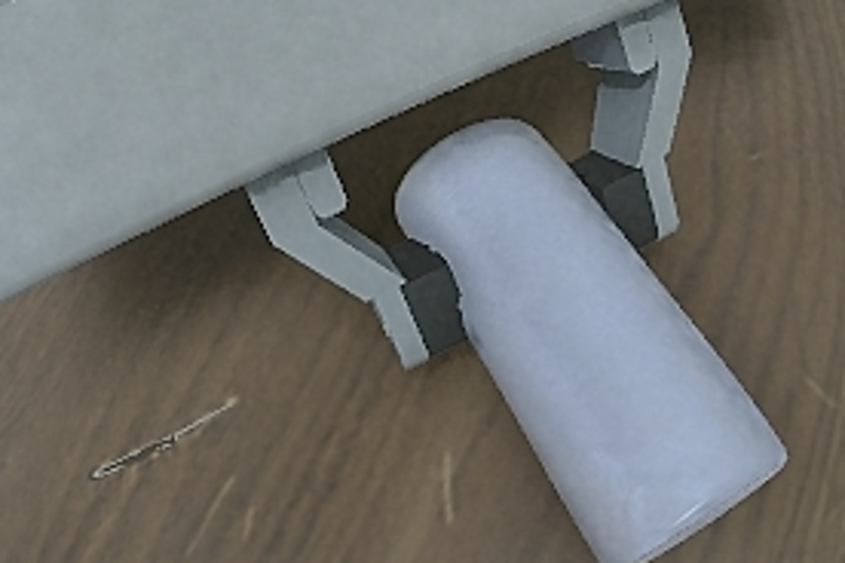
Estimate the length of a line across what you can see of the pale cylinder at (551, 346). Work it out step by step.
Physical size ~ 3.2 cm
Edges: (496, 384), (654, 278)
Size in the image = sqrt((654 - 496)**2 + (384 - 278)**2) = 190 px
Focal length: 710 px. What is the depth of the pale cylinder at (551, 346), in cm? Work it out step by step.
Distance = focal length * physical size / size in the image = 710 * 3.2 / 190 = 12.0 cm
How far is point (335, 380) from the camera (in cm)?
14.2
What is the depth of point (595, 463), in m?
0.10
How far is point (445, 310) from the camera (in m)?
0.12
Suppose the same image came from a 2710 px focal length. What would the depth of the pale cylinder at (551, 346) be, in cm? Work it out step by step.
Distance = focal length * physical size / size in the image = 2710 * 3.2 / 190 = 45.6 cm
